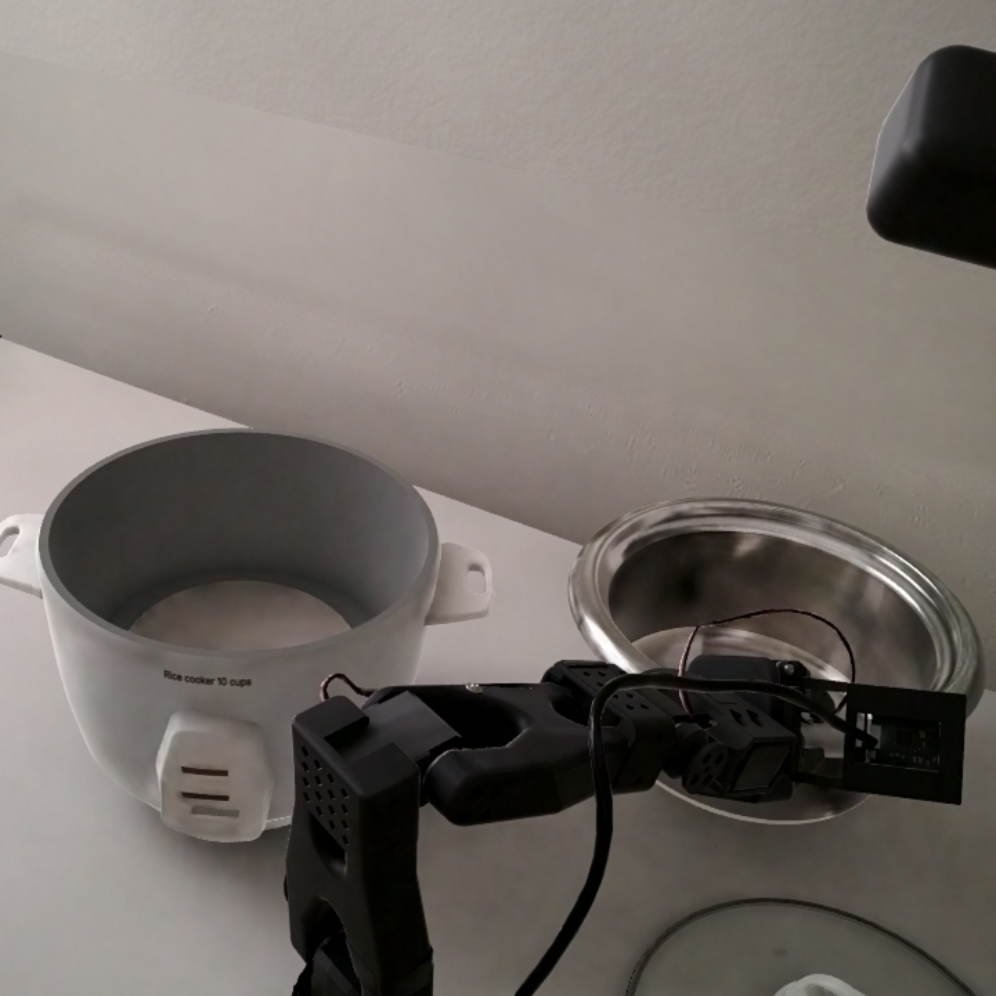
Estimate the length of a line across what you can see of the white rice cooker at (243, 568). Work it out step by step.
Real size ≈ 23.3 cm
Endpoints: (83, 738), (357, 449)
Size in the image = √((357 − 83)² + (738 − 449)²) = 398 px
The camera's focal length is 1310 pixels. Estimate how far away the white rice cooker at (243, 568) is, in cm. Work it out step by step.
Depth = focal length × real size ÷ size in the image = 1310 × 23.3 ÷ 398 = 76.7 cm
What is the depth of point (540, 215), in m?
0.946
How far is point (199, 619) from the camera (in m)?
0.787
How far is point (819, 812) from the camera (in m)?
0.721
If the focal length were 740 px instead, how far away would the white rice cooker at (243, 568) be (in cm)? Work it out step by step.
Depth = focal length × real size ÷ size in the image = 740 × 23.3 ÷ 398 = 43.3 cm
